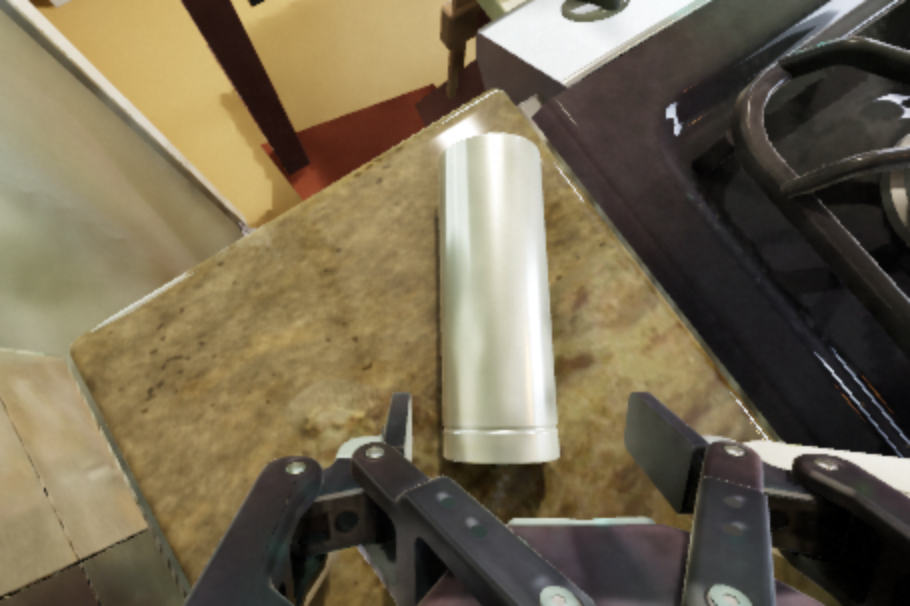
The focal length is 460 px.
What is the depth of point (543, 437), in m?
0.196
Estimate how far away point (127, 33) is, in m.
1.338
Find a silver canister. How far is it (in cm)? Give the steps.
Pixel: (513, 429)
Edges: (485, 134), (502, 463)
Size in pixels = √((502 − 485)² + (463 − 134)²) = 329 px
Physical size ≈ 15.1 cm
Depth = focal length × physical size ÷ size in pixels = 460 × 15.1 ÷ 329 = 21.1 cm
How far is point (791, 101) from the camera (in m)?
0.288
